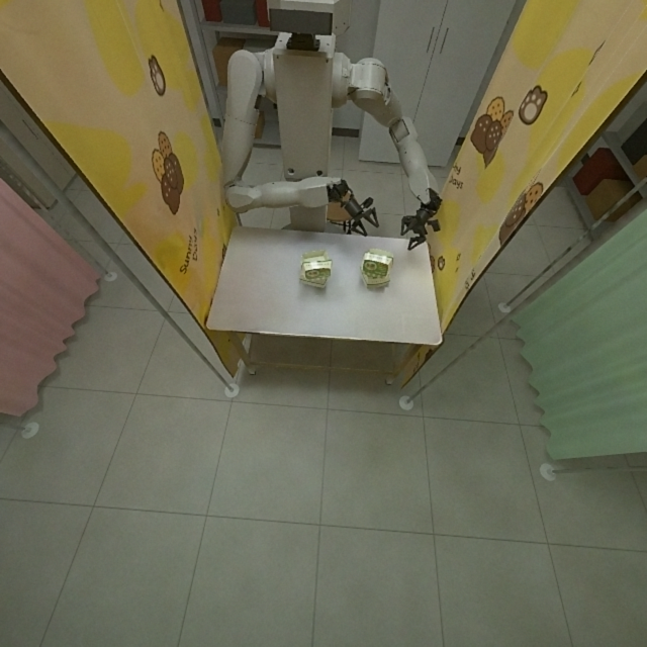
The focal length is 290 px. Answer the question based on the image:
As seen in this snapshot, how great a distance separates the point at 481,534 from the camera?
60.59 inches

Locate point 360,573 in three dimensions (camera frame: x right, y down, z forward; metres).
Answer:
(0.183, 1.241, 1.445)

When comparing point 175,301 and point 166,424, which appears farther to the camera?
point 175,301

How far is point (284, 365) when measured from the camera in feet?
5.739

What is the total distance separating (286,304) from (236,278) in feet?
0.925

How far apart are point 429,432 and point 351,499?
0.606m

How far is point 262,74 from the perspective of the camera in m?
1.013

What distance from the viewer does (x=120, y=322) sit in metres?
2.057

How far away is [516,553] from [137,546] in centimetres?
193.0

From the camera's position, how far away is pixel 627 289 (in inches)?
51.37

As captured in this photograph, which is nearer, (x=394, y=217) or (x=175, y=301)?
(x=175, y=301)

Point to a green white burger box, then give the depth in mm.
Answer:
[319, 264], 1149 mm

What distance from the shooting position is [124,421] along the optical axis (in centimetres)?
174.7

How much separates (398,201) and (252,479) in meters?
2.577

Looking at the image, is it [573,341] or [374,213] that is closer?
[374,213]

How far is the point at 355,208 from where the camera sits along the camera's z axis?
119.7 cm

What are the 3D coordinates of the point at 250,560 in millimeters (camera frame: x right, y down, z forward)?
(-366, 1184, 1455)

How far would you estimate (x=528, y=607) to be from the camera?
55.37 inches
